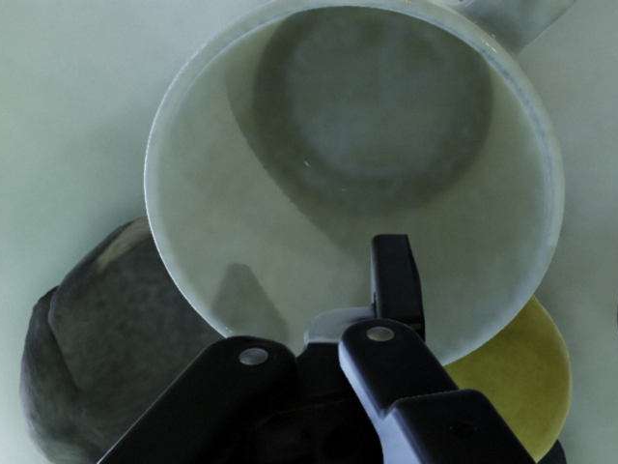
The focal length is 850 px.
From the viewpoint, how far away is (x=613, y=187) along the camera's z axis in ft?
0.923

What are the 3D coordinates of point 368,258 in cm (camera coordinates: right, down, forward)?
(1.8, 0.8, 25.2)

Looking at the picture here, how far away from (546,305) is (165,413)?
22.1cm

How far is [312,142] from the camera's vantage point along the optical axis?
0.281 m

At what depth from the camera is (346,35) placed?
0.871 ft

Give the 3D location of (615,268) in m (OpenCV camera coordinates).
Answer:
(0.105, 0.012, 0.293)

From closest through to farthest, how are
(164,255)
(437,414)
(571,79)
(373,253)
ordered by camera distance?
(437,414), (373,253), (164,255), (571,79)

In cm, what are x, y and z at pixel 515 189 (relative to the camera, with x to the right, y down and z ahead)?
(5.2, -1.1, 21.6)

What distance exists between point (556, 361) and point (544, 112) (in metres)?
0.108

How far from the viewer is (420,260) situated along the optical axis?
0.243m

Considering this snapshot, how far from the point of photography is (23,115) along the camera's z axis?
0.979ft

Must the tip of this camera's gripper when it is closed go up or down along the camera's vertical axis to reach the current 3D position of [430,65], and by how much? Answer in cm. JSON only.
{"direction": "up", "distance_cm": 6.0}

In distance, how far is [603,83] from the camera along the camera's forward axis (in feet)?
0.881

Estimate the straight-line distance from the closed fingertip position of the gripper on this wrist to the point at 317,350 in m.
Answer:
0.057

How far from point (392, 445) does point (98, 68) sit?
0.718 ft

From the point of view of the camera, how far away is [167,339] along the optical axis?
27.3 centimetres

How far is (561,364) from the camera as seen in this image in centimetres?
25.8

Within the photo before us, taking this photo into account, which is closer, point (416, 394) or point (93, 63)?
point (416, 394)

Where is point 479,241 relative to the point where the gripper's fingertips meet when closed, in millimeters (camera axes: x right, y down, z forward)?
(5, -6, 57)

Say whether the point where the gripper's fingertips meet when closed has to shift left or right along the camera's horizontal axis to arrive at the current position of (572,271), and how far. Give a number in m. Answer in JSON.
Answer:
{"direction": "right", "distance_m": 0.051}

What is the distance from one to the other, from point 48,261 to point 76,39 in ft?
0.287

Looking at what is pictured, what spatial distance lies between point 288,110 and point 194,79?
0.097 m

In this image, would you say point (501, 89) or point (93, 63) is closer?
point (501, 89)

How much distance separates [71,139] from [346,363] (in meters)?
0.208

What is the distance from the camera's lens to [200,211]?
0.713 ft

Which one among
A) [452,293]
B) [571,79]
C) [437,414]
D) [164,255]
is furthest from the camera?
[571,79]

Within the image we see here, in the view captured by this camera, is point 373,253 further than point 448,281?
No
